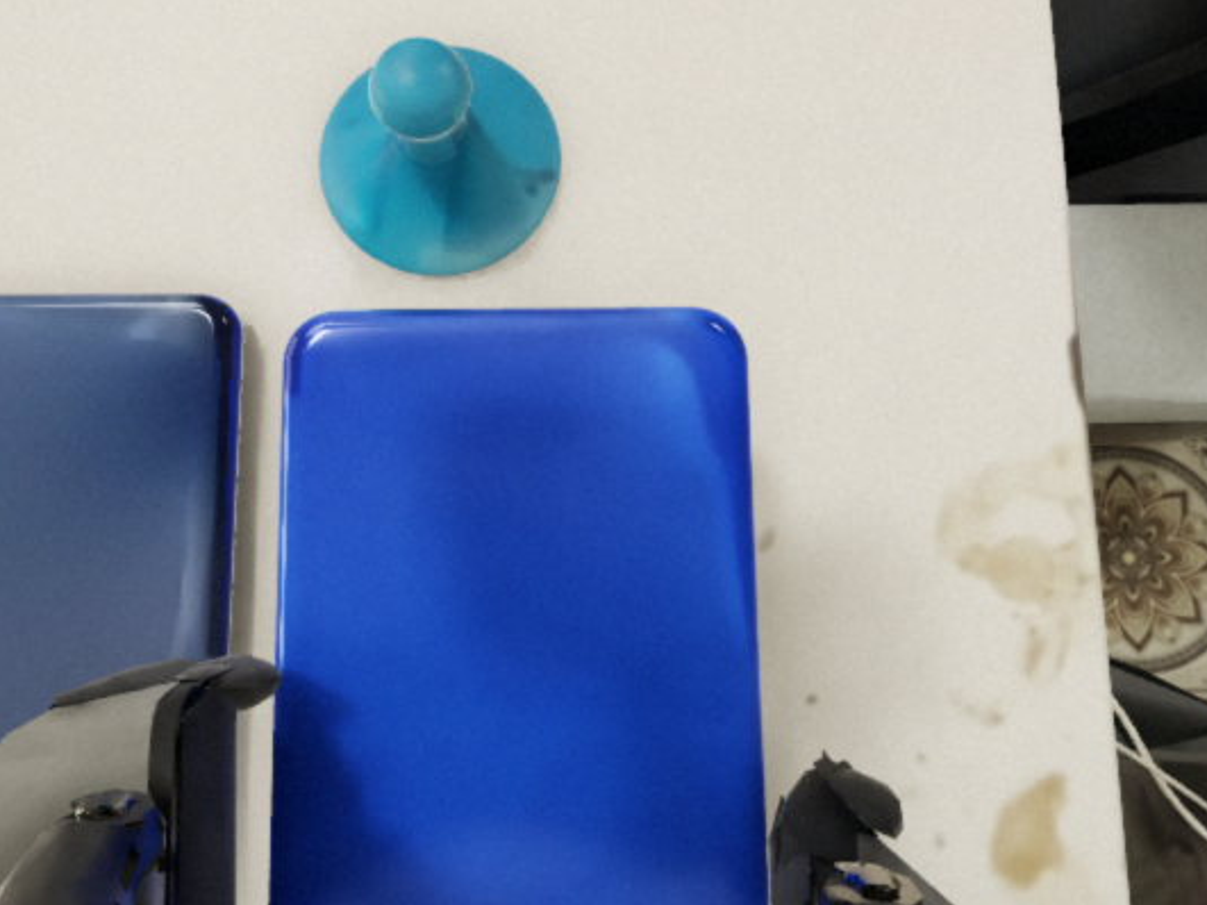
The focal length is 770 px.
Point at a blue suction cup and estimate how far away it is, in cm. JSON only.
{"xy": [464, 178], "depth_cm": 16.7}
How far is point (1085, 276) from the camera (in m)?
0.56
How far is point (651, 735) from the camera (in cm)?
11.9
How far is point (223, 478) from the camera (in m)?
0.16
